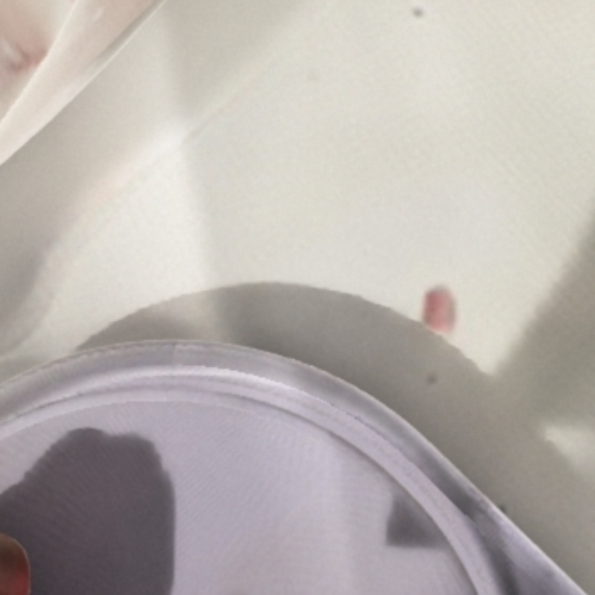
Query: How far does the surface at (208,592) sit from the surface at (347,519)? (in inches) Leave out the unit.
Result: 1.3
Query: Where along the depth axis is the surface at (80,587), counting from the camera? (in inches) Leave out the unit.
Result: 6.5
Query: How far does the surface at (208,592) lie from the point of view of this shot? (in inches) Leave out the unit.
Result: 6.4
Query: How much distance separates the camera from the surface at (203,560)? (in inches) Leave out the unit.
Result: 6.4
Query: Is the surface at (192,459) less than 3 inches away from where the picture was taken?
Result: No.
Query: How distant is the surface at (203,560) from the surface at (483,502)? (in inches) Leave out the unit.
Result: 2.5
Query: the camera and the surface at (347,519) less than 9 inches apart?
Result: Yes.
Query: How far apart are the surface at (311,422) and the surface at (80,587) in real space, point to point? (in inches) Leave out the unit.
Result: 2.3
